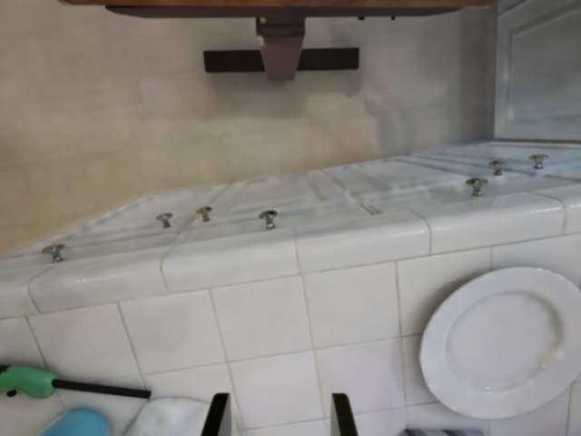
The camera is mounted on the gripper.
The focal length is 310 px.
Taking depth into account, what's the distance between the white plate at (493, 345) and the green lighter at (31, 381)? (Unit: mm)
Straight line: 570 mm.
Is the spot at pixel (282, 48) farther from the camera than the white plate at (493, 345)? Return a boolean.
True
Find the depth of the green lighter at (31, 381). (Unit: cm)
It's about 37.3 cm away.
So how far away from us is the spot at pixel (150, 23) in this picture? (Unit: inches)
The camera is 43.9 in from the spot at pixel (150, 23).
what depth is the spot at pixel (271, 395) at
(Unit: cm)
Looks like 41.1 cm.
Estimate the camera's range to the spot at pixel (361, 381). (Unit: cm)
It's 41.0 cm away.
